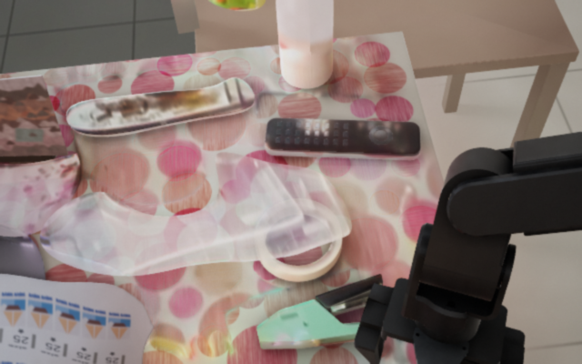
Depth to the pale pink bottle at pixel (296, 25), please. In millimeters, please. Reply in plain English.

The scene depth at the pale pink bottle at pixel (296, 25) is 841 millimeters.

Guess how far the translucent plastic wrap at pixel (276, 208) is from the lens. In millimeters, please. Reply in plain English.

Looking through the camera, the translucent plastic wrap at pixel (276, 208) is about 806 millimeters away.

Work out which of the green stapler at pixel (290, 328) and the black remote control at pixel (288, 137) is closer to the camera. Reply in plain English.

From the camera's viewpoint, the closer of the green stapler at pixel (290, 328) and the black remote control at pixel (288, 137) is the green stapler.

Depth of the spot at pixel (406, 159) from the viewer in millimeters? Reply in plain English.

The depth of the spot at pixel (406, 159) is 859 millimeters.

